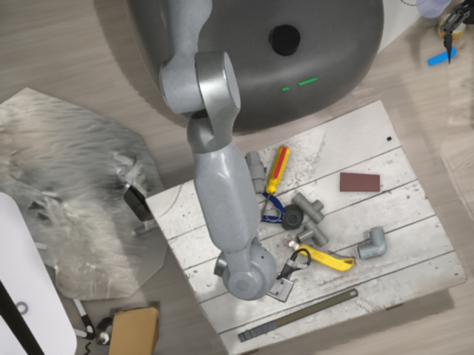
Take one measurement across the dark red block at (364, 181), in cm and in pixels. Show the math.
Physical span ≈ 8.4 cm
Opposite edges: (340, 181), (379, 181)
Apparent span = 379 - 340 = 39 px
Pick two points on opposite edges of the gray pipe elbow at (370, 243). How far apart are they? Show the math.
Physical span ≈ 5.9 cm
Opposite edges: (357, 247), (385, 240)
Apparent span = √((385 - 357)² + (247 - 240)²) = 29 px
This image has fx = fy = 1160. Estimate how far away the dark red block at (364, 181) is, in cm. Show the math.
Depth = focal length × physical span / apparent span = 1160 × 8.4 / 39 = 249.8 cm
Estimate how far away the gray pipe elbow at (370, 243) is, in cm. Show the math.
Depth = focal length × physical span / apparent span = 1160 × 5.9 / 29 = 236.0 cm
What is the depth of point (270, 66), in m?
2.471
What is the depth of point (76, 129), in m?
2.645
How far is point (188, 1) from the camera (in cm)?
189.2
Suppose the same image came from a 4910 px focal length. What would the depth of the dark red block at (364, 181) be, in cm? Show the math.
Depth = focal length × physical span / apparent span = 4910 × 8.4 / 39 = 1057.5 cm
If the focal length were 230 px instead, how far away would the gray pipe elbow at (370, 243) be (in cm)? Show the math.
Depth = focal length × physical span / apparent span = 230 × 5.9 / 29 = 46.8 cm
